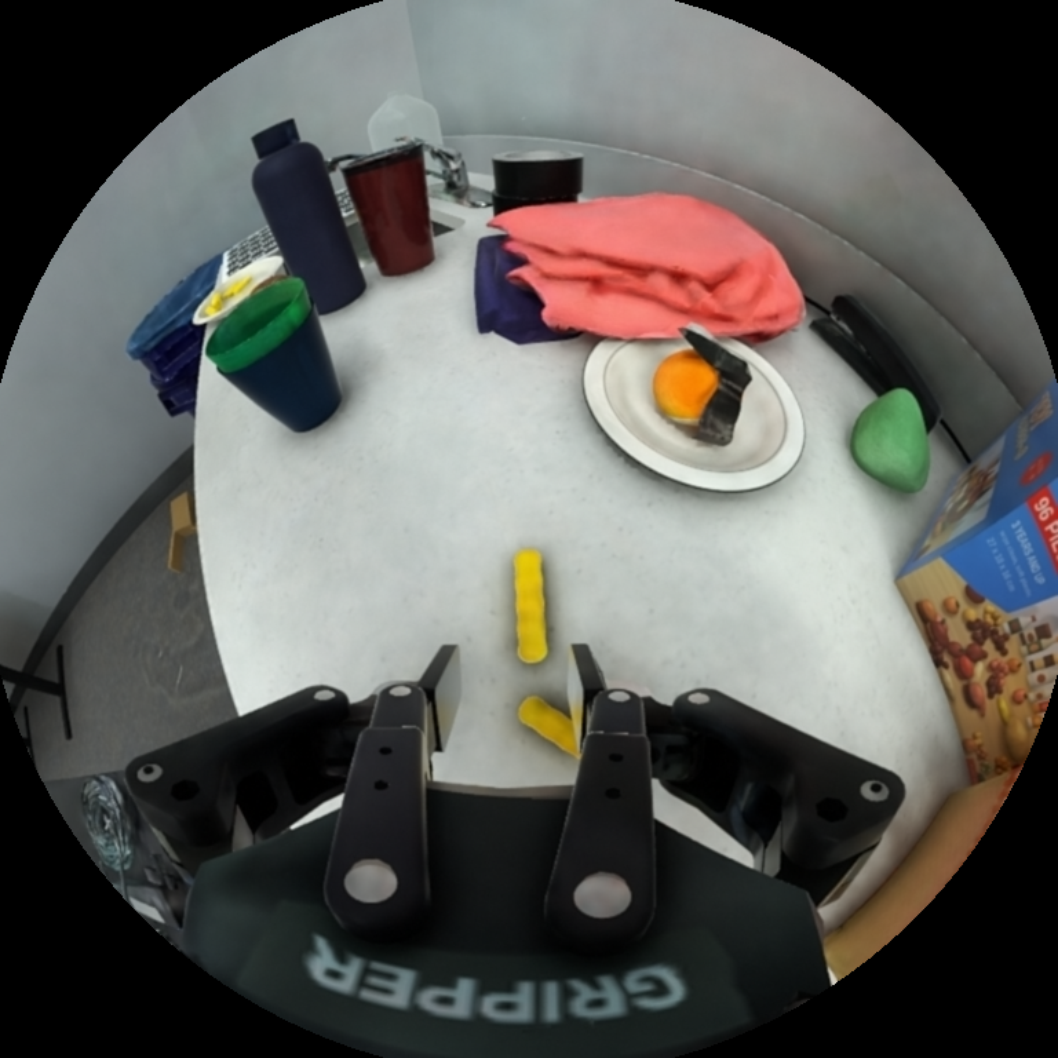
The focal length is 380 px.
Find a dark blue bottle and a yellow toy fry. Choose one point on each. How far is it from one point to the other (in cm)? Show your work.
Dark blue bottle: pixel (281, 185), depth ≈ 17.7 cm
Yellow toy fry: pixel (529, 639), depth ≈ 16.4 cm
Difference across the image ≈ 40.7 cm
Depth difference = 17.7 - 16.4 = 1.3 cm
Straight-line distance = √(difference across the image² + depth difference²) = √(40.7² + 1.3²) = 40.7 cm
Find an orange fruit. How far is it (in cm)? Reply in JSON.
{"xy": [717, 398], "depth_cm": 18.5}
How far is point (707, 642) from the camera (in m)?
0.168
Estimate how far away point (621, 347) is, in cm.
23.8
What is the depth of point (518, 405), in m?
0.238
